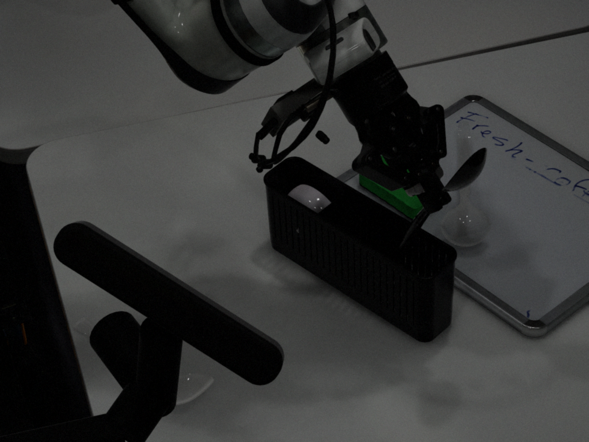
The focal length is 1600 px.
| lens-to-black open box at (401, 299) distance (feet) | 6 |
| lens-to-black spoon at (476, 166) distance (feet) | 5 |
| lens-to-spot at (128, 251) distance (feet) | 3 |
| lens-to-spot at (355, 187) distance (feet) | 7 |
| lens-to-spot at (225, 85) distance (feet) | 5 |
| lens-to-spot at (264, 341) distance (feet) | 3 |
